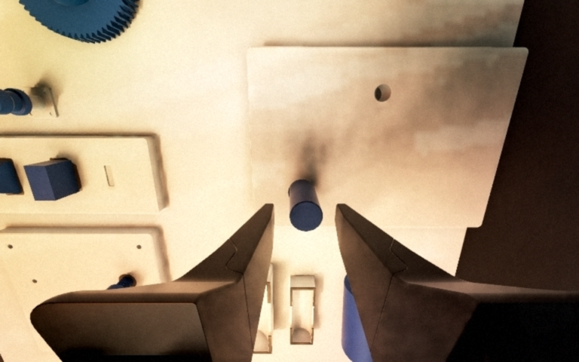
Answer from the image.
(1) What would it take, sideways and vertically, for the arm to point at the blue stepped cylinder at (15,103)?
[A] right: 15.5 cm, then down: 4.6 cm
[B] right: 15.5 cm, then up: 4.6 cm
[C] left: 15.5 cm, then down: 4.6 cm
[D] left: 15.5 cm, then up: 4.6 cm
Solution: D
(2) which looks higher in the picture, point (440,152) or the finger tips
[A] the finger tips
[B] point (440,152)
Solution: B
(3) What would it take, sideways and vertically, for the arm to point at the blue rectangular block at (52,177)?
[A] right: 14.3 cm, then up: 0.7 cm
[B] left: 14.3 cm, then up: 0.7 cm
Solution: B
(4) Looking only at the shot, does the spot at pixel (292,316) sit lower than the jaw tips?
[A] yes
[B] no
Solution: A
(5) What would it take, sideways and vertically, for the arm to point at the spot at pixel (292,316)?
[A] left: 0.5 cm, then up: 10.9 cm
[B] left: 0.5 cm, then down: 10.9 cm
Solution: B
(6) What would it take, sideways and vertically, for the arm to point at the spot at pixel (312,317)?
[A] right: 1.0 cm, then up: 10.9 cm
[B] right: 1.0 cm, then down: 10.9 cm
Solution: B
